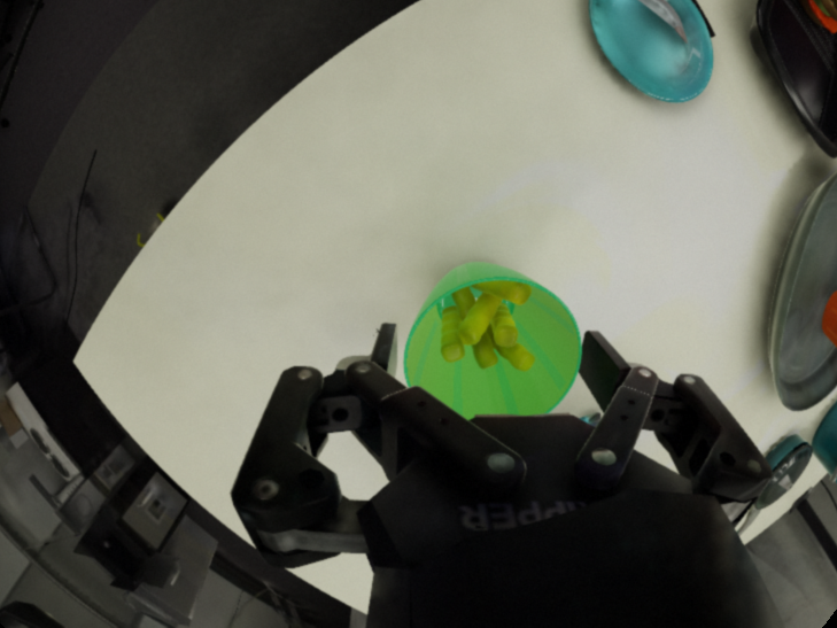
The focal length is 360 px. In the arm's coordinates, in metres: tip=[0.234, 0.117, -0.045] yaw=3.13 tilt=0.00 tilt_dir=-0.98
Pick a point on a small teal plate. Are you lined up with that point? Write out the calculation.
Small teal plate: at (650, 10)
Spot straight below the gripper: (484, 322)
Error right in the image ≈ 0.111 m
Error up in the image ≈ 0.202 m
Image right, in the arm's axes = (cos(yaw), sin(yaw)) = (cos(3.13), sin(3.13)) = (-1.000, 0.012)
Image up, in the arm's axes = (-sin(yaw), cos(yaw)) = (-0.012, -1.000)
Move = error right × image right + error up × image up = 0.111 × (-1.000, 0.012) + 0.202 × (-0.012, -1.000) = (-0.113, -0.201) m
New position = tip + move = (0.234, 0.117) + (-0.113, -0.201) = (0.121, -0.084) m
Distance to move = √((-0.113)² + (-0.201)²) = 0.231 m
Lined up (within 0.02 m)? 0.231 ≥ 0.02, so no
